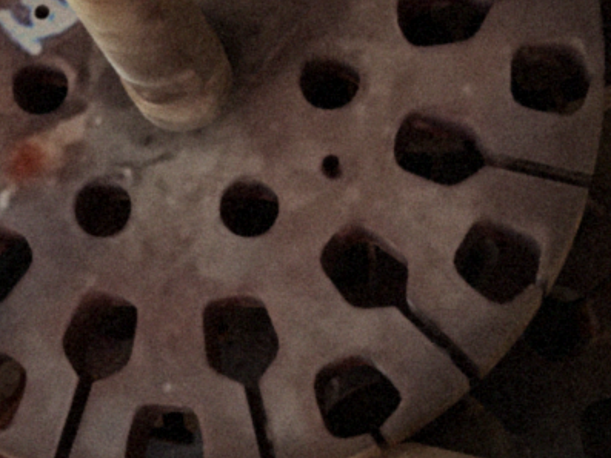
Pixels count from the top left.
How far off is the purple brown bare stator at 180,119 from the surface at 416,292?
4.8 cm
How far would I have to move to get from the surface at 582,137 to the surface at 270,76 in a straight line?
5.2 cm
Find the depth of the surface at 551,354.
29.8 cm
The surface at 488,94 and the surface at 334,120: distance?
2.5 cm
What's the length of the vector from the surface at 551,354 to the surface at 316,431?
9.0 cm
Depth to the purple brown bare stator at 180,119, please.
23.3 cm
How far into the scene is the surface at 582,137, counting from the camera?
23.0 cm
